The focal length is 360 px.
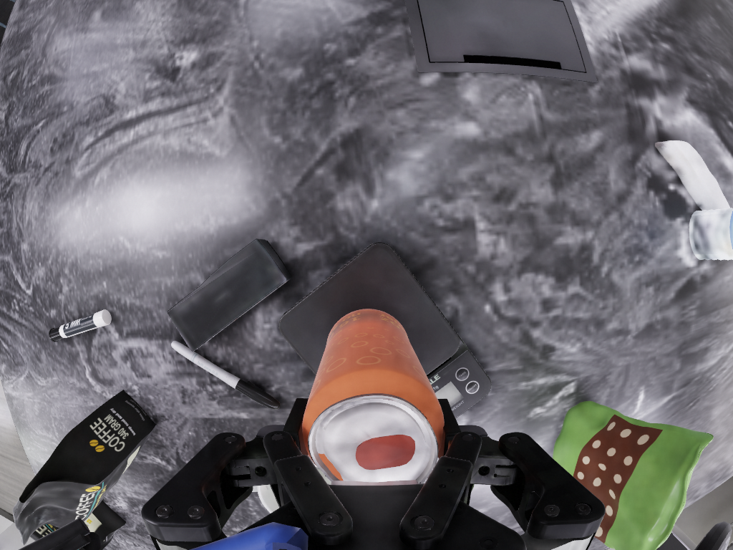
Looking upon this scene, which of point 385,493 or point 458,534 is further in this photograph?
point 385,493

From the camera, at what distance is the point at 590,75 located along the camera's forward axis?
319 millimetres

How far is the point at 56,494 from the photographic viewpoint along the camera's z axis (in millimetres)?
203

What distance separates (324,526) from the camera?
0.251 ft

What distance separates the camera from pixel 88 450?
0.251 metres

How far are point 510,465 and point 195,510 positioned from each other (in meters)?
0.116

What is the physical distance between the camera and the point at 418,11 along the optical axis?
31.5 centimetres

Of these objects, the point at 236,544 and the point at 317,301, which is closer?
the point at 236,544

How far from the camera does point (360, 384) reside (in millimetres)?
137

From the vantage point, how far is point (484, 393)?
33.8cm

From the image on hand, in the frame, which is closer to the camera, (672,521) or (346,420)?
(346,420)

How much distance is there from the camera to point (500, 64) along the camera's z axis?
32.0 centimetres

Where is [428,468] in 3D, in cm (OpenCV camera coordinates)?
(2.6, 8.1, 13.3)

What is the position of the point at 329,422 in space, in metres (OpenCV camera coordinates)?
(-0.015, 0.058, 0.133)

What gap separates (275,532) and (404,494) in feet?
0.161

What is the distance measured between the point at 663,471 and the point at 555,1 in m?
0.523

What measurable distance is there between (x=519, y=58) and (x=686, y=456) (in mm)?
422
